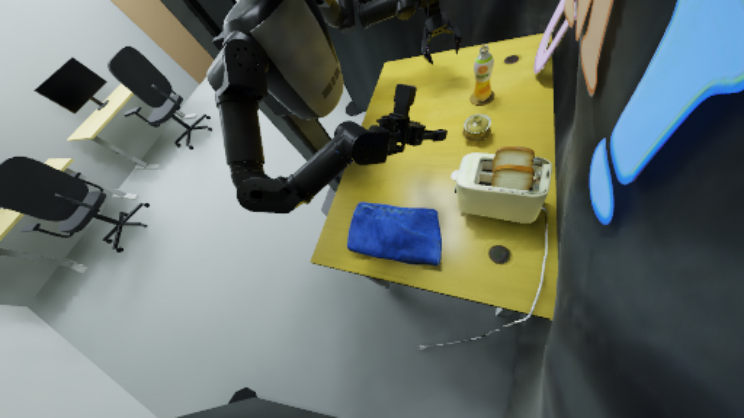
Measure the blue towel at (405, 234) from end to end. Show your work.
Actual span ≈ 32.9 cm
Opposite edges: (348, 229), (441, 238)
Span in pixels = √((441 − 348)² + (238 − 229)²) = 93 px
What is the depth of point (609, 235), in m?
0.336
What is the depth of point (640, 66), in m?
0.306
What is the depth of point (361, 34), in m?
1.695
